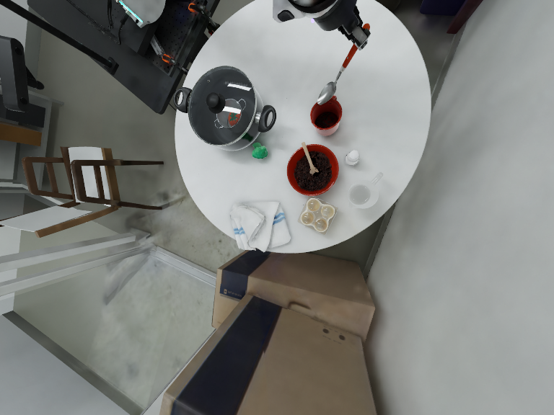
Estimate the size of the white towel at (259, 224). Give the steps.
Actual size ~ 18.1 cm
Edges: (253, 201), (266, 249)
Size in pixels = sqrt((266 - 253)**2 + (249 - 201)**2) = 50 px
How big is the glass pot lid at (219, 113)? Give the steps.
Actual size ~ 24.8 cm
Edges: (212, 145), (232, 66)
Size in pixels = sqrt((232 - 212)**2 + (145 - 66)**2) = 81 px
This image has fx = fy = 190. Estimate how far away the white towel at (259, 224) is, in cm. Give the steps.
Depth = focal length * actual size / size in pixels = 190 * 18.1 / 50 = 68.8 cm
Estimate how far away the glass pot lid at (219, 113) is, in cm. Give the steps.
Depth = focal length * actual size / size in pixels = 190 * 24.8 / 81 = 58.2 cm
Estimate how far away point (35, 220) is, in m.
1.20
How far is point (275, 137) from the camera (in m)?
0.69
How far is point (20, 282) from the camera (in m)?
1.05
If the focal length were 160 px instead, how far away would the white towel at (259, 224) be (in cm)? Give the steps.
Depth = focal length * actual size / size in pixels = 160 * 18.1 / 50 = 57.9 cm
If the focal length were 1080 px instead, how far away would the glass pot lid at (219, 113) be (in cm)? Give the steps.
Depth = focal length * actual size / size in pixels = 1080 * 24.8 / 81 = 330.7 cm
